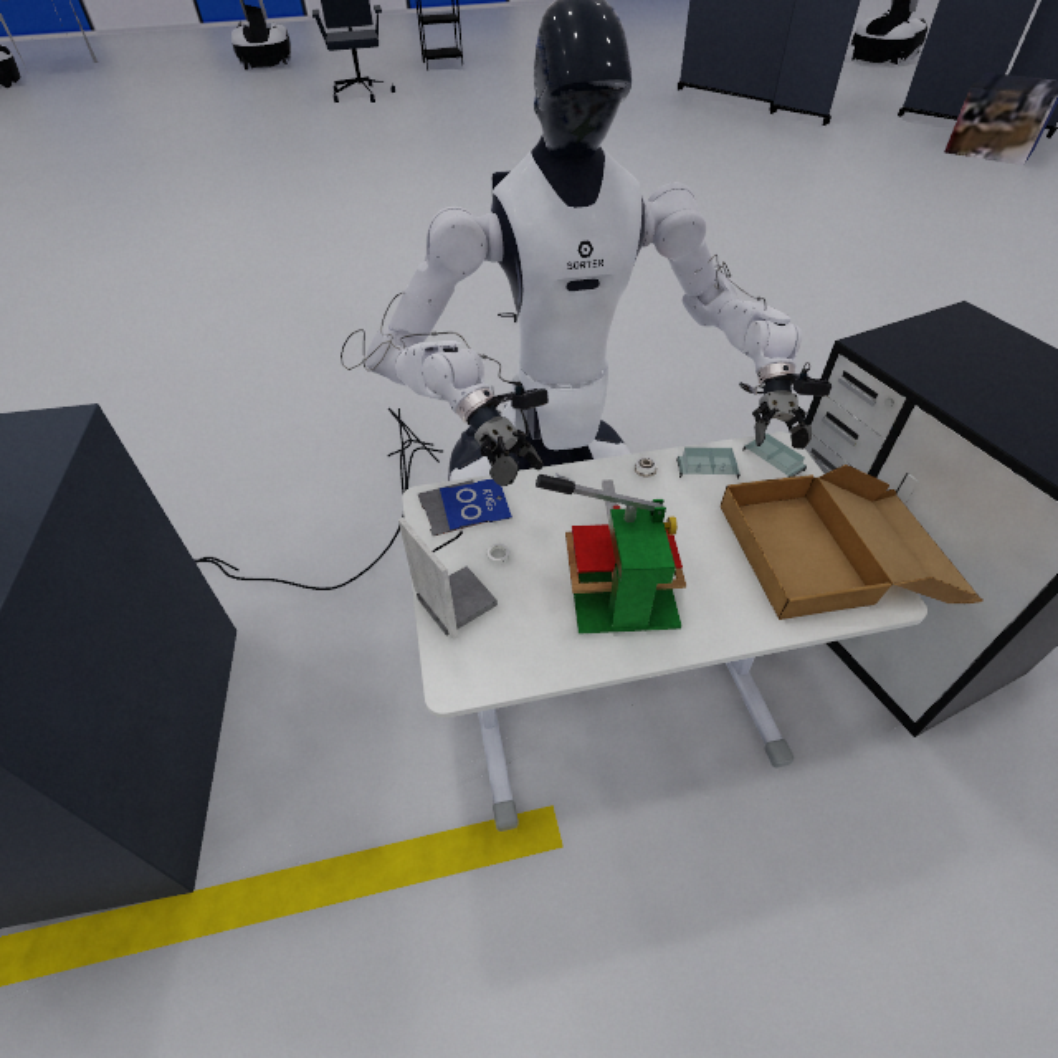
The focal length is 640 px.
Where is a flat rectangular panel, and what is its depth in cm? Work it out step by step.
Pixel: (475, 496)
Opposite edges: (444, 509), (505, 497)
Size in the image = √((505 − 444)² + (509 − 497)²) = 62 px
True size ≈ 14.2 cm
Depth = focal length × true size ÷ size in the image = 640 × 14.2 ÷ 62 = 146.6 cm
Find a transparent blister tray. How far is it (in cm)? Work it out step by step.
Pixel: (706, 465)
Opposite edges: (678, 461), (737, 463)
Size in the image = √((737 − 678)² + (463 − 461)²) = 59 px
True size ≈ 13.6 cm
Depth = focal length × true size ÷ size in the image = 640 × 13.6 ÷ 59 = 147.5 cm
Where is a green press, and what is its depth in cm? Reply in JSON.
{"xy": [620, 556], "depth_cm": 112.7}
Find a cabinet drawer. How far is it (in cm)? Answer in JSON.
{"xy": [867, 395], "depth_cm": 154.8}
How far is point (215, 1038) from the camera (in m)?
1.361
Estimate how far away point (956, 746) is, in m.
1.755
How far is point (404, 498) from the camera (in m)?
1.494
